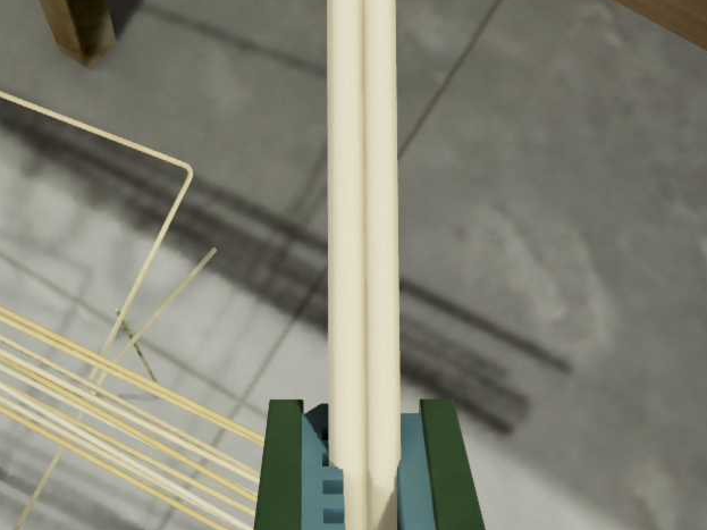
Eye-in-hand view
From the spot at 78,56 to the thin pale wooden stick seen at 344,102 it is 736 mm.
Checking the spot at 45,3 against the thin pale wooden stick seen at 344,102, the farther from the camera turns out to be the spot at 45,3.
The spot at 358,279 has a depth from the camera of 126 mm.
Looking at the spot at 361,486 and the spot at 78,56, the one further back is the spot at 78,56.
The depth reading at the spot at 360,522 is 122 mm.
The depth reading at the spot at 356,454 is 123 mm.
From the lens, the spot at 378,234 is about 127 mm away.
